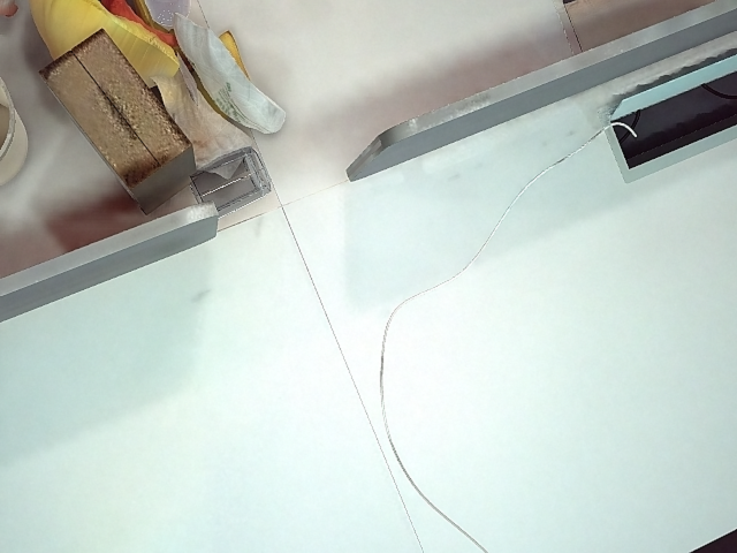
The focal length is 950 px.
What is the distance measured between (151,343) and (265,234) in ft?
0.725

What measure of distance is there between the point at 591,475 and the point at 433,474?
0.798 feet

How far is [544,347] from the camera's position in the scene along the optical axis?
4.682 feet

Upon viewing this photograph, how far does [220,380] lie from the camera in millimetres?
1344

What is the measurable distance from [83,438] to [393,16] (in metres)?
0.746

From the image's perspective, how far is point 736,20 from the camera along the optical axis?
1.282 metres

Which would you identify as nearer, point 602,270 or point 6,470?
point 6,470

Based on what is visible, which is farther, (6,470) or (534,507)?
(534,507)

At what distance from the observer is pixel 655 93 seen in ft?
4.688

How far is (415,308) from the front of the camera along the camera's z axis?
139.6cm

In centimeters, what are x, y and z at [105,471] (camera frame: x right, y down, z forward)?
(-36.2, 26.9, 131.3)

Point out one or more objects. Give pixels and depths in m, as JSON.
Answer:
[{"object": "carton", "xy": [91, 91], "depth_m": 1.082}, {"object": "clear container", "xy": [244, 176], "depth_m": 1.288}, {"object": "white plastic bag", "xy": [212, 52], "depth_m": 1.253}]

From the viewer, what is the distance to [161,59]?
123.5 centimetres

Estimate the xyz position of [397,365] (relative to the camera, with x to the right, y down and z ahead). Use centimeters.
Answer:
(4.3, 13.0, 138.8)

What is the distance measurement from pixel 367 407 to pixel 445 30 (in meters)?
0.567

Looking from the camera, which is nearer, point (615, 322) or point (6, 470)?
point (6, 470)

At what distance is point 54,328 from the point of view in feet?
4.293

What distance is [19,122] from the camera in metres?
1.215
